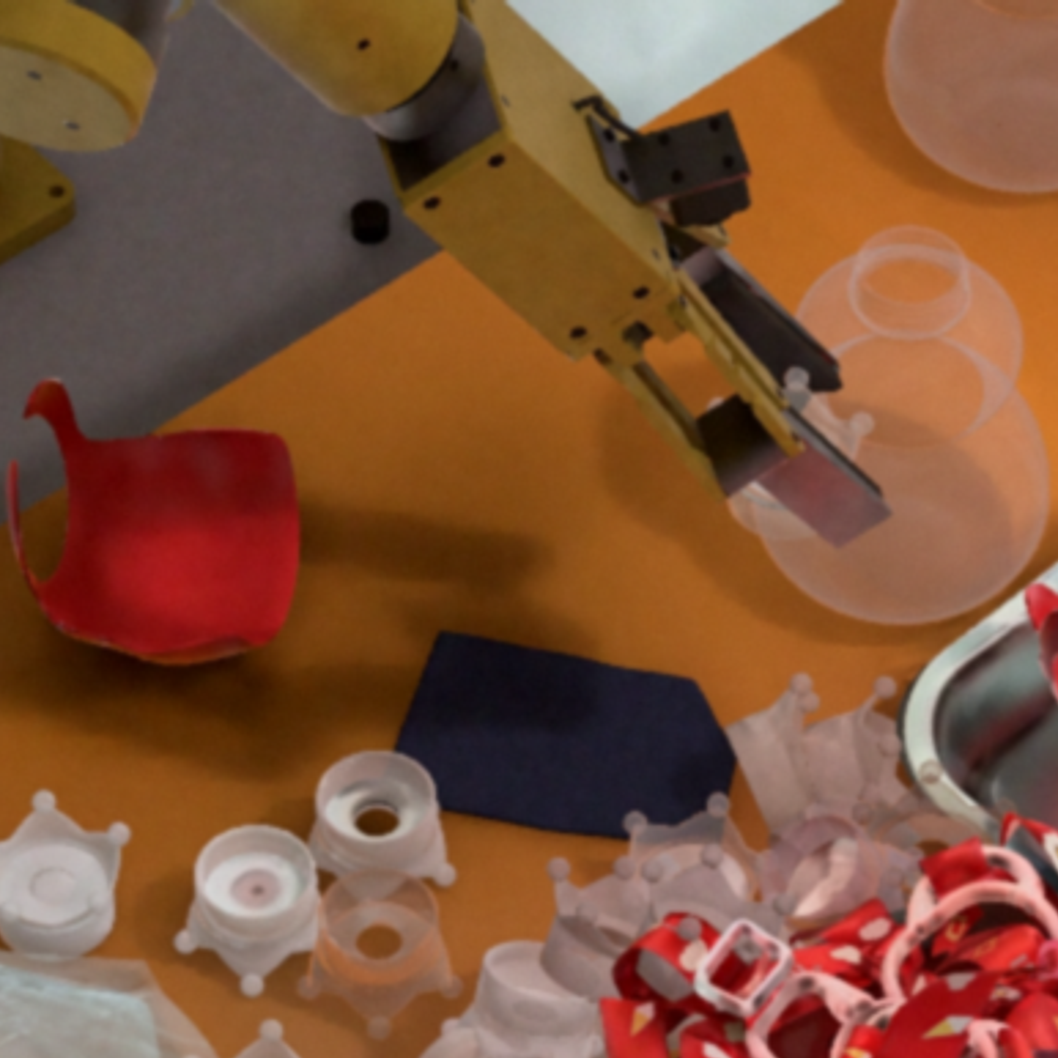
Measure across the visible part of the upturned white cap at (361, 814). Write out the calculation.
Actual span ≈ 3.9 cm
Edge pixels: (315, 812), (437, 819)
Span in pixels = √((437 − 315)² + (819 − 812)²) = 122 px
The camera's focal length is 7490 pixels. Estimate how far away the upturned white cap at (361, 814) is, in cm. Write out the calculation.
Depth = focal length × actual span ÷ span in pixels = 7490 × 3.9 ÷ 122 = 239.4 cm
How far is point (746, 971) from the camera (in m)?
2.304
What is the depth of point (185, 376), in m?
2.935
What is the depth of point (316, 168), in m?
3.010
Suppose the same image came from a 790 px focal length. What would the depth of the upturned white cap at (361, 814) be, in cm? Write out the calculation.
Depth = focal length × actual span ÷ span in pixels = 790 × 3.9 ÷ 122 = 25.3 cm
